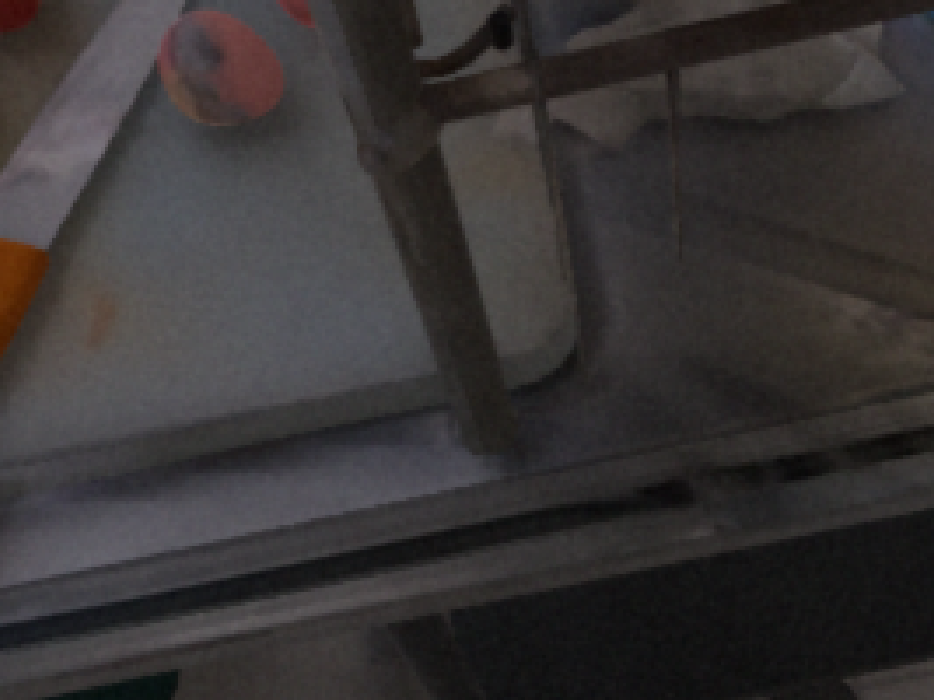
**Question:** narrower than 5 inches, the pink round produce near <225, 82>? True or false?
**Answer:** True

